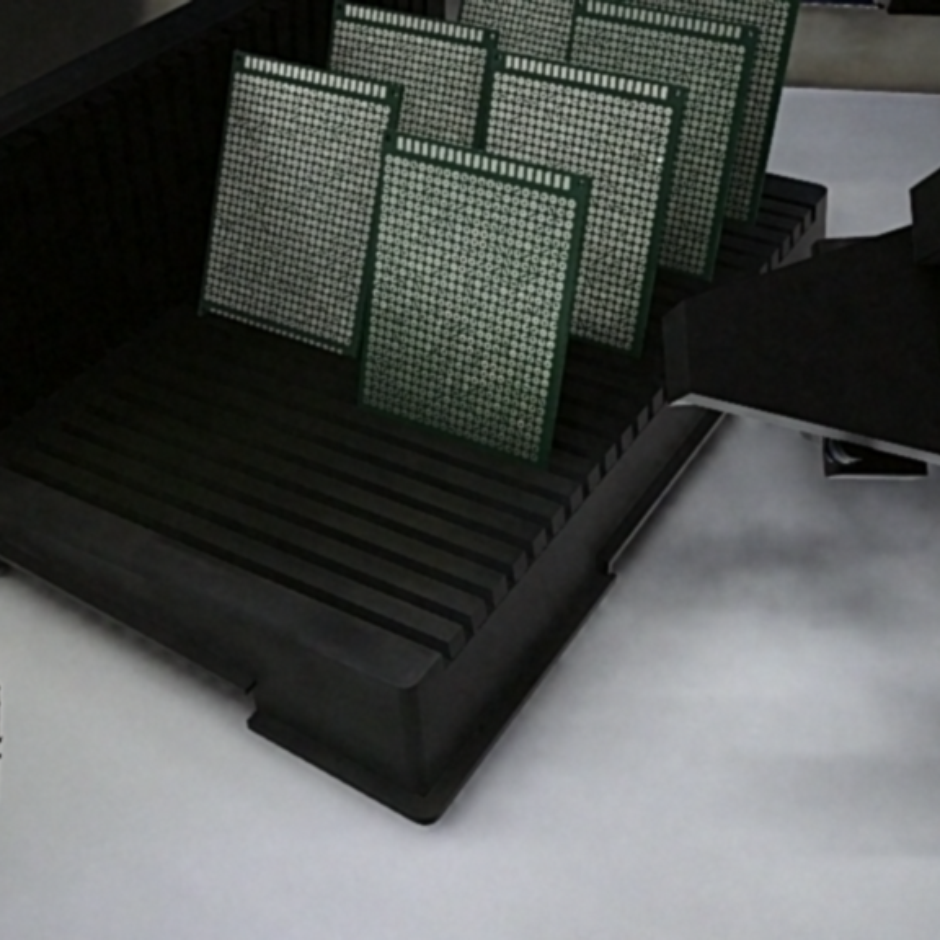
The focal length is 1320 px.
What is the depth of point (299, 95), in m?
0.379
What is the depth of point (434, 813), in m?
0.301
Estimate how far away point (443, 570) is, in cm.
31.3
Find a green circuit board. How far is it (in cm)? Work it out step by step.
Location: (478, 372)
Endpoints: (444, 437), (488, 152)
Size in pixels = sqrt((488 - 444)^2 + (437 - 152)^2) = 288 px
Actual size ≈ 7.6 cm
Distance = focal length * actual size / size in pixels = 1320 * 7.6 / 288 = 34.8 cm
